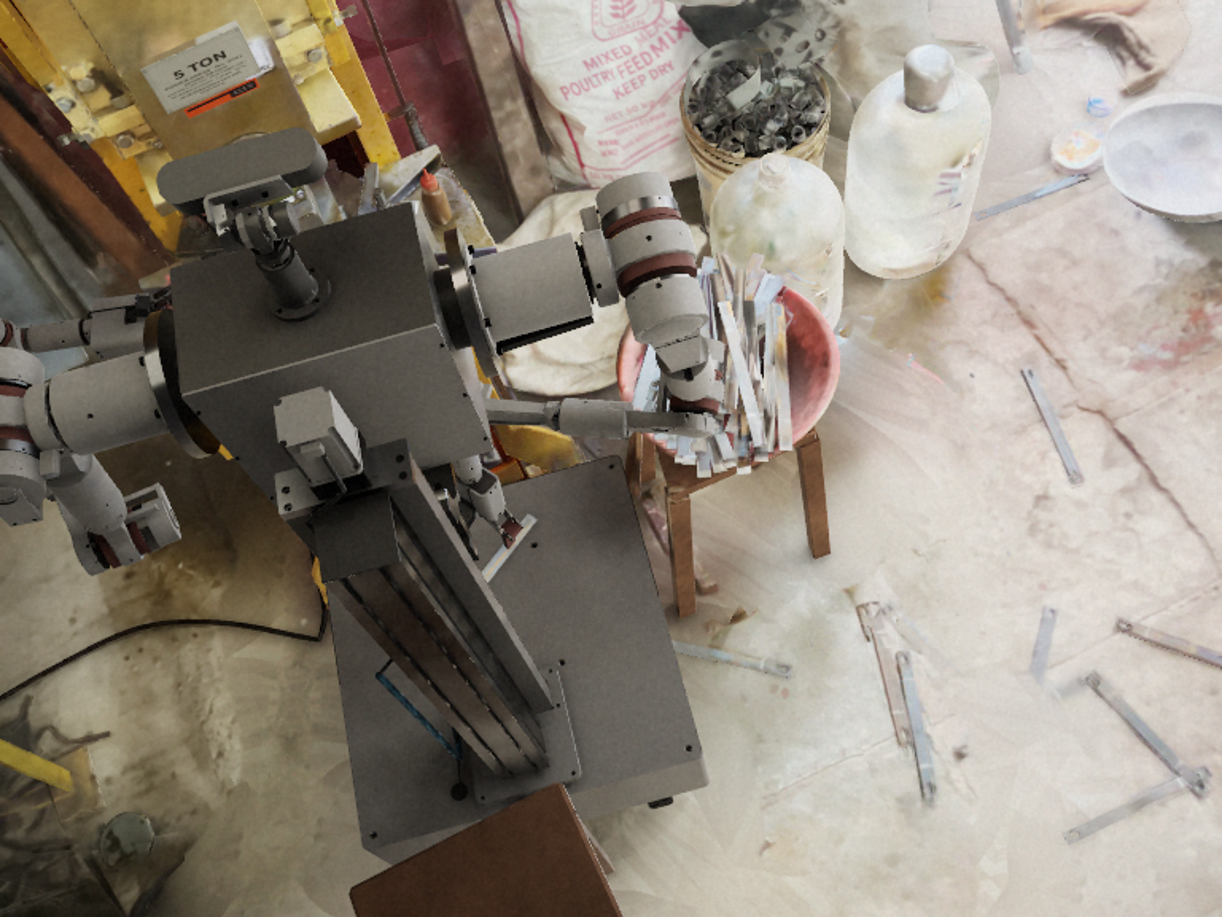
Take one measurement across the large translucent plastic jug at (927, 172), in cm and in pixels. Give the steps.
Physical span ~ 27.3 cm
Opposite edges: (846, 166), (980, 177)
Span in pixels = sqrt((980 - 846)**2 + (177 - 166)**2) = 134 px
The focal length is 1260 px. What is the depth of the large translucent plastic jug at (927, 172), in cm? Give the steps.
Depth = focal length * physical span / span in pixels = 1260 * 27.3 / 134 = 256.7 cm
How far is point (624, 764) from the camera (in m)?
1.986
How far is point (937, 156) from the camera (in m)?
2.464
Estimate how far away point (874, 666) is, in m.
2.393
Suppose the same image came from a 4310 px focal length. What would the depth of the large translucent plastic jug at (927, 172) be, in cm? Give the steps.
Depth = focal length * physical span / span in pixels = 4310 * 27.3 / 134 = 878.1 cm
